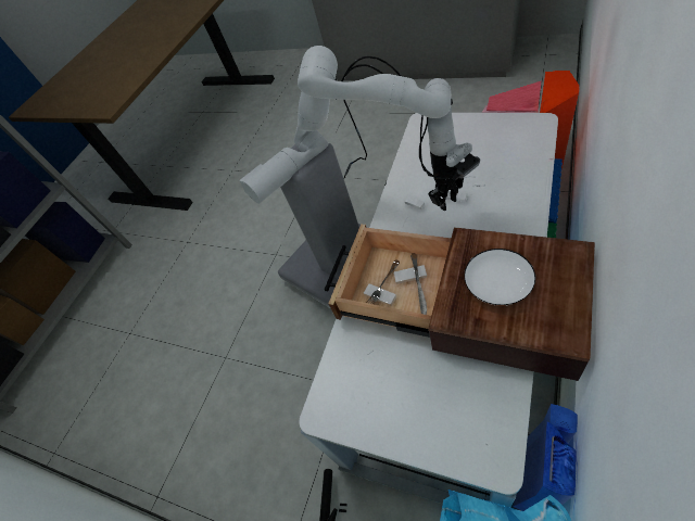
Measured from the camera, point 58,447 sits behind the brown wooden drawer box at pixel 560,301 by 0.825 meters.
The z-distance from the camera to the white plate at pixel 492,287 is 1.158 meters.
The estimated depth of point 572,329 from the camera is 1.047 meters.
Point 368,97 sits 1.106 meters from the camera.
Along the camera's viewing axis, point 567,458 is 1.056 meters out.
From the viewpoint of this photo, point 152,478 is 1.744 meters away.
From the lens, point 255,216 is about 2.503 meters away.
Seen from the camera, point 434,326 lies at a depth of 1.134 meters.
